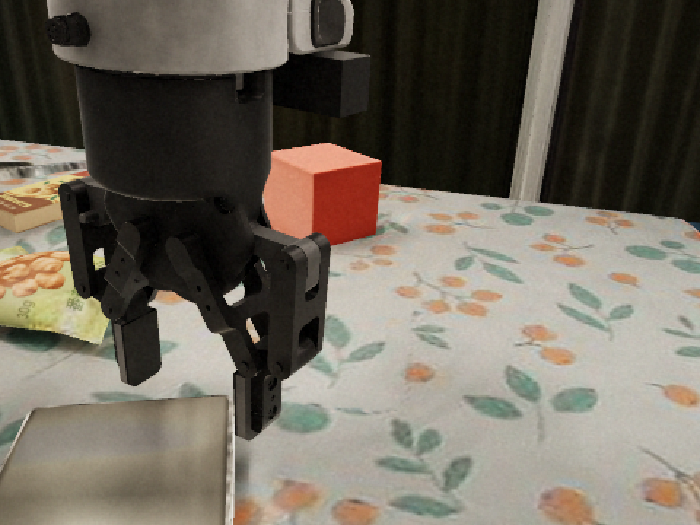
(1) How far do you reckon the point at x=124, y=18 is from the green yellow snack bag @ x=35, y=285?
Solution: Approximately 25.6 centimetres.
(2) Order the silver ladle @ x=8, y=171 and the point at x=321, y=85 by distance to the camera: which is closest?
Solution: The point at x=321, y=85, I think.
(3) Checking: how far is the point at x=242, y=111 from my camera right now?
Solution: Roughly 24.9 centimetres from the viewpoint.
